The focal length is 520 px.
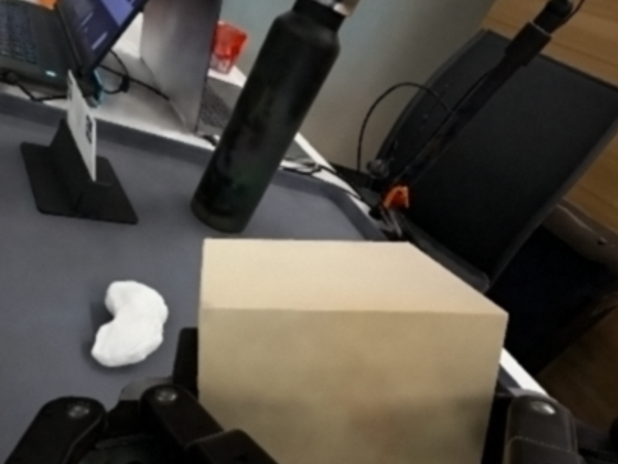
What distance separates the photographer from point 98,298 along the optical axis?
0.377 meters

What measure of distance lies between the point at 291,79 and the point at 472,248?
117.4cm

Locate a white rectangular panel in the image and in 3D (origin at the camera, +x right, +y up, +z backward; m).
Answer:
(82, 119), at (-0.206, 0.104, -0.445)

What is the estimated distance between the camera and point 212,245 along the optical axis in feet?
0.535

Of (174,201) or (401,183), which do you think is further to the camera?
(401,183)

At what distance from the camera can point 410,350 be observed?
4.90 inches

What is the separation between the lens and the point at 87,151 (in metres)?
0.445

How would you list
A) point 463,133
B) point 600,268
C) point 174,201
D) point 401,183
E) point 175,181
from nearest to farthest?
point 174,201 < point 175,181 < point 401,183 < point 463,133 < point 600,268

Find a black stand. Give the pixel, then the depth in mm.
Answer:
(55, 169), 494 mm

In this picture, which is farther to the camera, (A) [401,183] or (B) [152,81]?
(B) [152,81]

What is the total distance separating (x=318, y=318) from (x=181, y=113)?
2.527 feet

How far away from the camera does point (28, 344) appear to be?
0.307m

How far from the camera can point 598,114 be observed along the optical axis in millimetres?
1426

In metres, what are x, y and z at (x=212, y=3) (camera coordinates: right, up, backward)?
(-0.136, 0.314, -0.709)

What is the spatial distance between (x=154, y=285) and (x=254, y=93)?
0.213m

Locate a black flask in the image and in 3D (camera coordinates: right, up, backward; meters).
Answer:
(306, 38), at (-0.006, 0.175, -0.483)

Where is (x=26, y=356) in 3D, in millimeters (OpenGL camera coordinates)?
(-179, -79, -299)

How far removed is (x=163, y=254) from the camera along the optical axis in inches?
18.68

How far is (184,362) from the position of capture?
129mm

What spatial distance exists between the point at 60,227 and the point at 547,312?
1719mm
